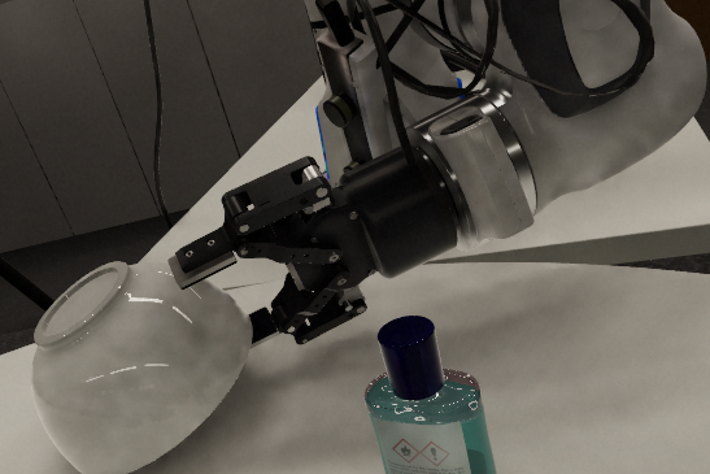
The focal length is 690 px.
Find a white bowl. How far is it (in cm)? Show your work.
Pixel: (103, 395)
Edges: (50, 440), (210, 280)
Span in pixels = √((210 - 50)² + (440 - 280)²) = 226 px
Physical span ≈ 13.9 cm
Distance from the camera = focal length × physical span / span in pixels = 690 × 13.9 / 226 = 42.4 cm
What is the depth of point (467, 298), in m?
0.51
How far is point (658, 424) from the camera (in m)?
0.35
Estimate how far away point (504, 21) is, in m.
0.37
